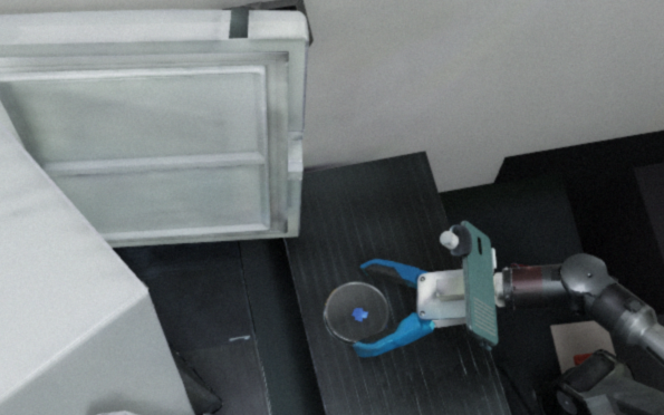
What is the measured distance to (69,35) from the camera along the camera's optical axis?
2.533 feet

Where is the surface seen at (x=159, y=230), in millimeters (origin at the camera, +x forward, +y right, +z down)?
(1101, -234, 31)

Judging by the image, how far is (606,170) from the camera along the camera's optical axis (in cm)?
149.6

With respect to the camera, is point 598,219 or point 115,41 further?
point 598,219

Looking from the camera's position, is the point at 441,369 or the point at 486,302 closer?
the point at 486,302

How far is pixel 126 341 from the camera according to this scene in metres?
0.688

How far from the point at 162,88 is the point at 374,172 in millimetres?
493

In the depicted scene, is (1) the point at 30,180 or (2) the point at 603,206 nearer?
(1) the point at 30,180

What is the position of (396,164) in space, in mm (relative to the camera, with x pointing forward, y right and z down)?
(1269, 104, -69)

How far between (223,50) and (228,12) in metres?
0.038

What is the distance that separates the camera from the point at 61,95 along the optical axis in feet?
2.723

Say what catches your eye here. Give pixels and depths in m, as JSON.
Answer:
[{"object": "clear petri dish", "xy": [344, 307], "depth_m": 1.140}]

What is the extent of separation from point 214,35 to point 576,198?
101.2 centimetres

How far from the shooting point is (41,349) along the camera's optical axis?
0.620m

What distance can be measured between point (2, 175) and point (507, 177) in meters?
0.948

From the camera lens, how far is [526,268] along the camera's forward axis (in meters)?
1.031

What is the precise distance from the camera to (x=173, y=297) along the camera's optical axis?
1150 mm

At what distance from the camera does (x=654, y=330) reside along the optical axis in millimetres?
939
